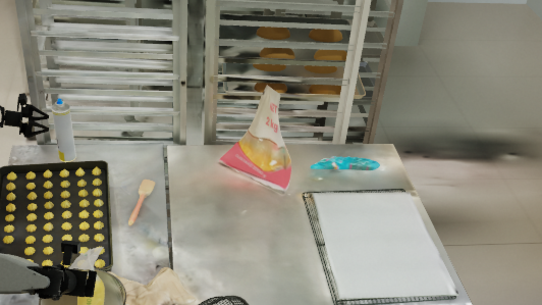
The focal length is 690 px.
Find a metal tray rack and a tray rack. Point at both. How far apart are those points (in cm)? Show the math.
Metal tray rack: at (55, 90), depth ≈ 267.1 cm
Tray rack: at (210, 108), depth ≈ 281.8 cm
Offset in the image plane ≈ 58.6 cm
Depth offset = 281.8 − 267.1 = 14.7 cm
Total distance = √(offset in the image plane² + depth offset²) = √(58.6² + 14.7²) = 60.4 cm
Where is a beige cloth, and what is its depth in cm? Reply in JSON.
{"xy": [171, 291], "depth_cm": 219.1}
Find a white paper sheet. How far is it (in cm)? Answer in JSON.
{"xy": [361, 242], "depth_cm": 245.4}
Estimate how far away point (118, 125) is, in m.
2.807
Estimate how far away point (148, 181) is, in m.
2.641
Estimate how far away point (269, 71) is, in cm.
302.0
